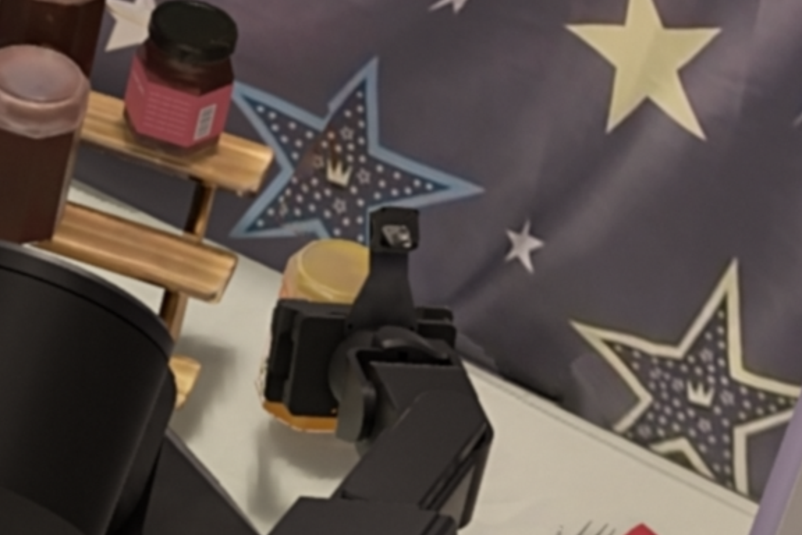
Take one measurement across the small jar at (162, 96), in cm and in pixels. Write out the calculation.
Actual size ≈ 6.6 cm
Endpoints: (126, 87), (226, 112)
Size in pixels = sqrt((226 - 126)^2 + (112 - 87)^2) = 103 px
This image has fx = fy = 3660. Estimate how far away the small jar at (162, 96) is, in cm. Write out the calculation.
Depth = focal length * actual size / size in pixels = 3660 * 6.6 / 103 = 234.5 cm
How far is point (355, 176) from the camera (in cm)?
248.0
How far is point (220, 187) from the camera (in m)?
2.321
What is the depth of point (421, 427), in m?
2.095
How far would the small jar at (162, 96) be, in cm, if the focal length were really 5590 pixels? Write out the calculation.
Depth = focal length * actual size / size in pixels = 5590 * 6.6 / 103 = 358.2 cm
